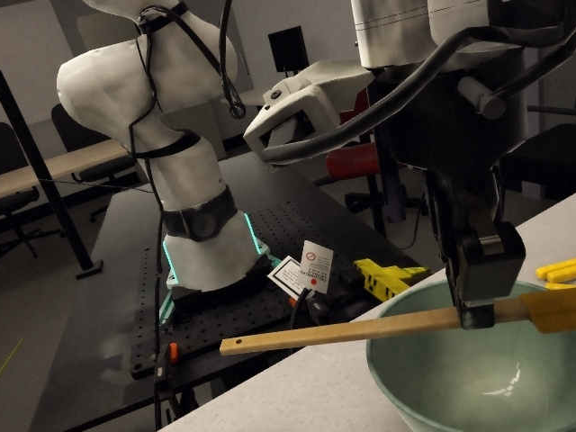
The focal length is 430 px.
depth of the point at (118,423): 66.1 inches
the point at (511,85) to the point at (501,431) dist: 11.4 inches
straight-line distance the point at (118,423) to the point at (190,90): 61.0 inches
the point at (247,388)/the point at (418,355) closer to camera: the point at (418,355)
